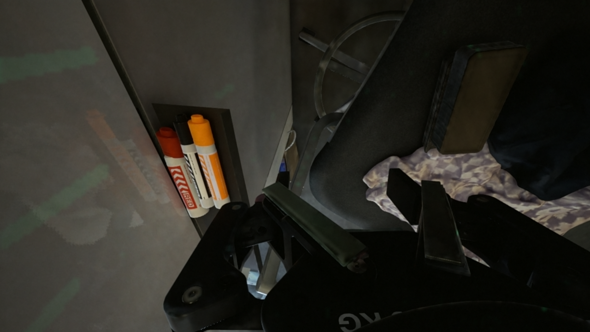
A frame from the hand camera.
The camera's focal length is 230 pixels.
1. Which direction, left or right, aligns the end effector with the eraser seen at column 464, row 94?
The lateral correction needed for the eraser seen at column 464, row 94 is to the right.
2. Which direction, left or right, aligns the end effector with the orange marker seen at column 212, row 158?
The lateral correction needed for the orange marker seen at column 212, row 158 is to the left.
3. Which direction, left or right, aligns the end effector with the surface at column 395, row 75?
The lateral correction needed for the surface at column 395, row 75 is to the right.
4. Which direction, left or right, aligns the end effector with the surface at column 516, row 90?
The lateral correction needed for the surface at column 516, row 90 is to the right.
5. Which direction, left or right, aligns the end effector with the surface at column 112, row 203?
The lateral correction needed for the surface at column 112, row 203 is to the left.
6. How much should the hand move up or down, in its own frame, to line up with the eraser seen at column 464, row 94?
In the gripper's frame, the eraser seen at column 464, row 94 sits relative to its pointing line, up or down, at 52 mm up.
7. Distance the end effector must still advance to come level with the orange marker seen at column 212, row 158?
The axial distance from the jaws to the orange marker seen at column 212, row 158 is 59 mm.
